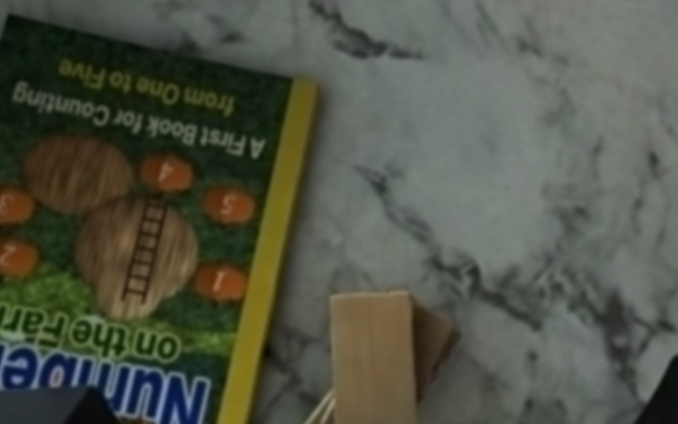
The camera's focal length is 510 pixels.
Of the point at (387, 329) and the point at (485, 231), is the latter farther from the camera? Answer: yep
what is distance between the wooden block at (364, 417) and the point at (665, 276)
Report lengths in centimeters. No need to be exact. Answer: 15 cm
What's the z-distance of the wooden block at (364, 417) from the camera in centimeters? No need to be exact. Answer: 15 cm
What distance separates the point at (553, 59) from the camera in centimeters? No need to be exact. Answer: 22 cm
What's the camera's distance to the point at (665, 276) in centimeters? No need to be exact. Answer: 21 cm
